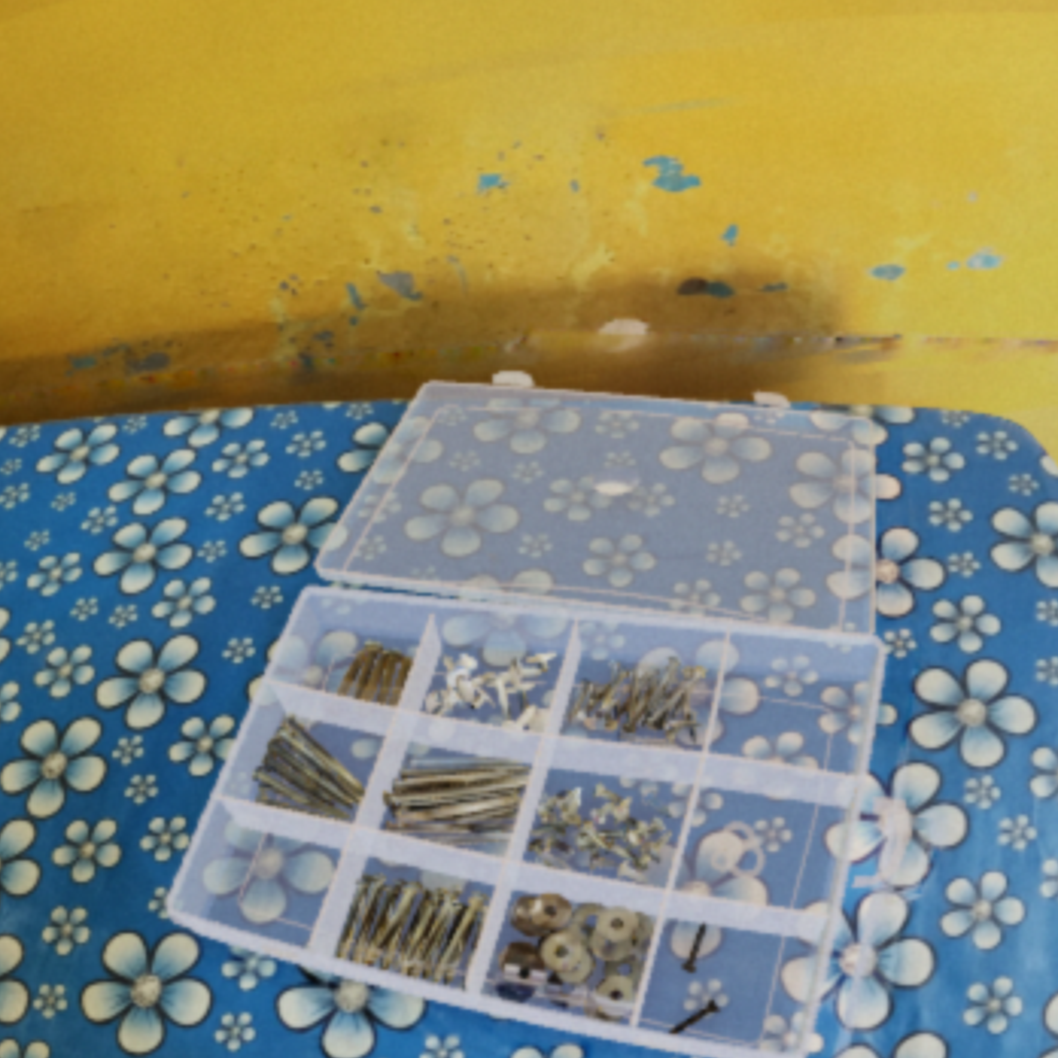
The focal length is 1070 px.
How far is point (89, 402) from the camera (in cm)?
88.7
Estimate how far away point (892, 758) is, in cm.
45.3
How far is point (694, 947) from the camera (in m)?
0.406
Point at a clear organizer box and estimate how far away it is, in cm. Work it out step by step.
Location: (646, 509)
Edge pixels: (285, 627), (869, 756)
Apparent size = sqrt((869 - 285)^2 + (756 - 627)^2) = 598 px
True size: about 28.7 cm
Distance = focal length * true size / apparent size = 1070 * 28.7 / 598 = 51.4 cm
